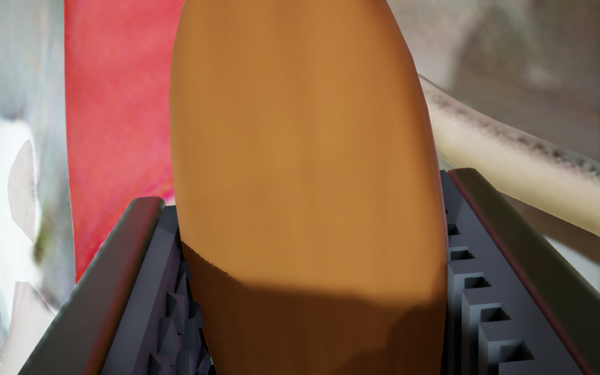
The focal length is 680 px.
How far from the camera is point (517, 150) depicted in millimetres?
195

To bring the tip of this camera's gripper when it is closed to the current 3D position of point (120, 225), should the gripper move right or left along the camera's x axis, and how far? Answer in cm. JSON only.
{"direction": "left", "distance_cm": 1.7}

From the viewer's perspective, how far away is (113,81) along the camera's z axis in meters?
0.21

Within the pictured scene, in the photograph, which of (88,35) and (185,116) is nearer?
(185,116)

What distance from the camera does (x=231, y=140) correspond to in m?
0.05

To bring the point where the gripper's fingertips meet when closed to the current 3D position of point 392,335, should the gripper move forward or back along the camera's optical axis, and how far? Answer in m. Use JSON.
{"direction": "back", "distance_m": 0.018}

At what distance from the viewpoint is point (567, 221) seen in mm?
196

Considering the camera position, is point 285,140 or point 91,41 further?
point 91,41

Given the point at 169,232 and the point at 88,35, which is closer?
the point at 169,232

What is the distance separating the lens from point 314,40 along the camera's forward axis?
40 mm

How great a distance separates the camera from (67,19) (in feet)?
0.70

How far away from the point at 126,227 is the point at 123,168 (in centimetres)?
15.3

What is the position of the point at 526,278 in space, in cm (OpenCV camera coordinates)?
(1.5, 0.6, 4.6)

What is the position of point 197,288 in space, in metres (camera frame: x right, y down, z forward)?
(-0.009, 0.009, 0.060)

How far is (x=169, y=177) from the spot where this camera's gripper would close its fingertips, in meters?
0.14

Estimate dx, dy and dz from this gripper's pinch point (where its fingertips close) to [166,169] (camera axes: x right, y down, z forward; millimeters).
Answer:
(-41, -16, 134)

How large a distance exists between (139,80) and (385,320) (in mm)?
170

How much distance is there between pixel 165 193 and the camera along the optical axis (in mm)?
204

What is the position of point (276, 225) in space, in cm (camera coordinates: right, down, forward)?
(-0.2, 0.3, 5.0)

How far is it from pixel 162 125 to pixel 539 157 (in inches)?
4.35

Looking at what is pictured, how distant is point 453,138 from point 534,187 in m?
0.03

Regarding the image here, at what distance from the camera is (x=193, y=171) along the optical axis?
51 millimetres

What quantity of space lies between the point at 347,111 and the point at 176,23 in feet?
0.56

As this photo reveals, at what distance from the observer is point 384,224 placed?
0.151ft

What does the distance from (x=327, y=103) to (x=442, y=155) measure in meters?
0.17
